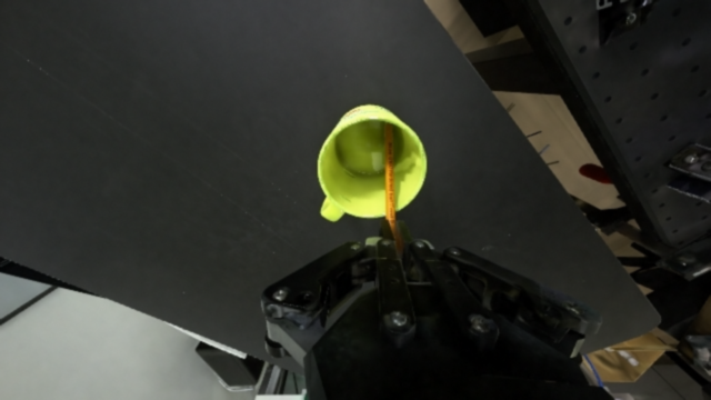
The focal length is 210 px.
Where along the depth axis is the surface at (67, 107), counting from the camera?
236 millimetres.

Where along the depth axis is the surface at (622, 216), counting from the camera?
344 millimetres.

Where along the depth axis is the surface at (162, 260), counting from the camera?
353 millimetres.

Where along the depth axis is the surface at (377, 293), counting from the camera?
86 millimetres.

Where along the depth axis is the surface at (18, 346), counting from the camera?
614 millimetres.

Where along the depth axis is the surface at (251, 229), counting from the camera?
315 millimetres.

